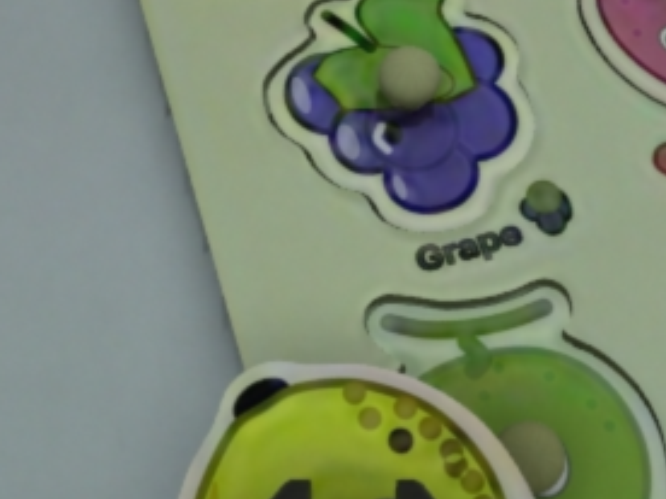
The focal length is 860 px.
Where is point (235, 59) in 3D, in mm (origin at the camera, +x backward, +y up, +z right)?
(-177, 39, -20)

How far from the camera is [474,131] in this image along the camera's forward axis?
0.169 metres

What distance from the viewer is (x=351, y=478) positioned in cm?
11.6

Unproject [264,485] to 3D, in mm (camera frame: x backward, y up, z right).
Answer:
(-117, -32, -9)

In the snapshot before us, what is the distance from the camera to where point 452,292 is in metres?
0.158

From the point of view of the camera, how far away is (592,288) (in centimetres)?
15.7

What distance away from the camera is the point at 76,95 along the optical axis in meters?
0.183

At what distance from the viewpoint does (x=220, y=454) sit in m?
0.118

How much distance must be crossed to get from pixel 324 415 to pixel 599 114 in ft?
0.293

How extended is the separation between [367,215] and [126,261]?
0.158 ft

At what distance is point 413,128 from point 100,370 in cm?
7.6

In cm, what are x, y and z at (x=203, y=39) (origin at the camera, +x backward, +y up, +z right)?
(-17.9, 4.3, -2.6)

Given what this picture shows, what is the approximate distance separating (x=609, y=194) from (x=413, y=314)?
4.5 cm

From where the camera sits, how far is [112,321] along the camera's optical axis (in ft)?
0.542

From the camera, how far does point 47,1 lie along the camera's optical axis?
0.630 ft

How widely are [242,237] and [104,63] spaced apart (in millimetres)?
54

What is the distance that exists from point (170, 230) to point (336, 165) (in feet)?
0.117

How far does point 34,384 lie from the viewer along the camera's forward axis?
0.529 feet
